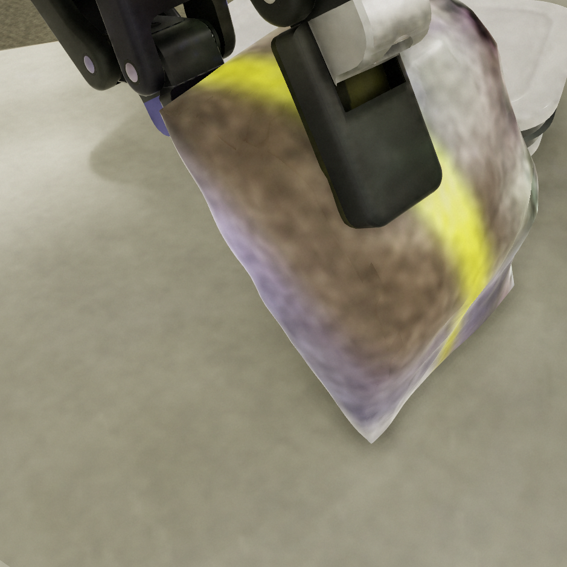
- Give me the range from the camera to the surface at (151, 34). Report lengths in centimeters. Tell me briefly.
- The surface at (151, 34) sits about 15.1 centimeters away.
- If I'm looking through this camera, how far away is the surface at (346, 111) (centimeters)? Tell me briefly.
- Looks like 12.2 centimeters.
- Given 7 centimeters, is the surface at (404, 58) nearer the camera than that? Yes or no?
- no
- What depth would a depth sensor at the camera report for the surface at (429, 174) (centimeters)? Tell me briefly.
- That's 12.7 centimeters.
